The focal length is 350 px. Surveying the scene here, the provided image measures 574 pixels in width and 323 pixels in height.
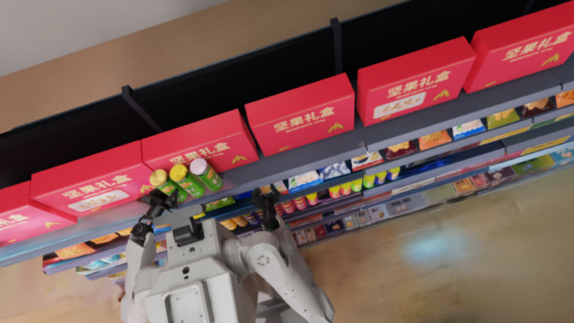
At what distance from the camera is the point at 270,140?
1.496 meters

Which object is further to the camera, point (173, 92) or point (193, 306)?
point (173, 92)

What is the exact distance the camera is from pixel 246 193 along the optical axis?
71.38 inches

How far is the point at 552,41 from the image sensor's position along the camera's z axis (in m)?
1.391

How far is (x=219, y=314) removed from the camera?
1.021 m

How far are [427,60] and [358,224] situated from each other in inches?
59.80

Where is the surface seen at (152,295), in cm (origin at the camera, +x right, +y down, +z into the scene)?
(-41.0, 41.0, 105.8)

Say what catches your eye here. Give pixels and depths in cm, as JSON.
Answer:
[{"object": "red gift box", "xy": [81, 185], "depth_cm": 139.9}, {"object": "green chip can", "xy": [195, 191], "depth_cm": 152.0}]

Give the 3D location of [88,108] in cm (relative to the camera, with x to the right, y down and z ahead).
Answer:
(-82.5, -22.2, 143.8)

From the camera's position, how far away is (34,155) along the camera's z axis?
5.212ft

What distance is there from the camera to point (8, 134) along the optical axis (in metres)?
1.448

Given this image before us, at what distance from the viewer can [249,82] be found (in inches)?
60.43

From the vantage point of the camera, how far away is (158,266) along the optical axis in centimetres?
129.0

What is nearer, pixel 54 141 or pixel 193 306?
pixel 193 306

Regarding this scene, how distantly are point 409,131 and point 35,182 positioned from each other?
1.596 m

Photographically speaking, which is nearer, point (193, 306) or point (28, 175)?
point (193, 306)

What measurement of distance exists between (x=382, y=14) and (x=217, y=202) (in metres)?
1.172

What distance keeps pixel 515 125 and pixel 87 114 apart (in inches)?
80.19
